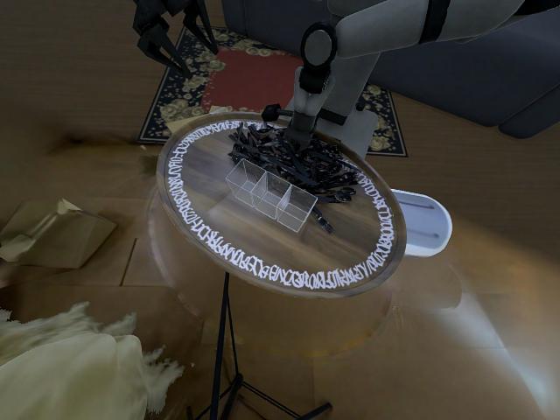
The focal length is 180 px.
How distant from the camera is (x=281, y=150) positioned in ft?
1.83

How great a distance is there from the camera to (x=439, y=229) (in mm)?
593

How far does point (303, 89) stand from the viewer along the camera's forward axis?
38.9 cm

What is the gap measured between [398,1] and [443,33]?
0.08 metres

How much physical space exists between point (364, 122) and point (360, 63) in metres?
0.40

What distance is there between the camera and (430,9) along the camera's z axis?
0.24 m

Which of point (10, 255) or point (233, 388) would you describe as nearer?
point (233, 388)

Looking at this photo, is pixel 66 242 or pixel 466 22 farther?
pixel 66 242

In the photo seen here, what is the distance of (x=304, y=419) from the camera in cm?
53.1

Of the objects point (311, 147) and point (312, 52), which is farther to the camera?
point (311, 147)

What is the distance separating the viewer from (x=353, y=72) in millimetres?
579

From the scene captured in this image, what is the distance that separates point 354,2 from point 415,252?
0.72m

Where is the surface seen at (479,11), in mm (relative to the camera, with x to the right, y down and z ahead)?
(250, -249, 226)

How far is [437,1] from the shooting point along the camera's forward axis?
0.770ft

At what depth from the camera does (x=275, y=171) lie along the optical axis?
1.866 ft

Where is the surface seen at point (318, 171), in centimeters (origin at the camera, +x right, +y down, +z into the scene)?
(11.3, -11.3, 53.5)

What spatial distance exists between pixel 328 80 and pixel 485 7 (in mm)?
214
